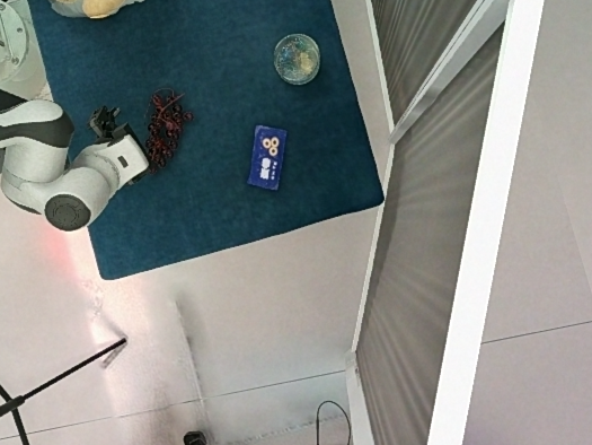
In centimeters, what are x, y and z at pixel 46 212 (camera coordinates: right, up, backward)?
(-39.4, 1.5, -141.5)

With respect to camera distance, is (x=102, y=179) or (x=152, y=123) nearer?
(x=102, y=179)

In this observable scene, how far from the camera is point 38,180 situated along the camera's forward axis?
4.708ft

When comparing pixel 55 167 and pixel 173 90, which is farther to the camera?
pixel 173 90

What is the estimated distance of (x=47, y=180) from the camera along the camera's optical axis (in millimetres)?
1444

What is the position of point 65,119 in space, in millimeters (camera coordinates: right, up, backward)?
(-365, 164, -1422)

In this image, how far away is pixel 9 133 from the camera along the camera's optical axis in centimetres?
136.1

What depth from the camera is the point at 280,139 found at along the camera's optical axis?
1.839m

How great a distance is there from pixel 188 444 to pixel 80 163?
1.265m

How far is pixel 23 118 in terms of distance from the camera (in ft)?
4.545

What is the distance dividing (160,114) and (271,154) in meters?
0.242

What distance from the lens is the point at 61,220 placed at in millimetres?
1420

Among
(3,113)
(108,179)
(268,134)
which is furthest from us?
(268,134)

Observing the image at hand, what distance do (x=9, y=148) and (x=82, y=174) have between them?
12.1 centimetres

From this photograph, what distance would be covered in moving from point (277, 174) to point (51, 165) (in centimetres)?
54.2

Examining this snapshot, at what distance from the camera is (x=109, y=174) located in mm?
1501

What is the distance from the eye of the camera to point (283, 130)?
184.4cm

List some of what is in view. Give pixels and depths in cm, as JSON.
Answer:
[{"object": "blue cookie packet", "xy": [265, 160], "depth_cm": 183.3}]
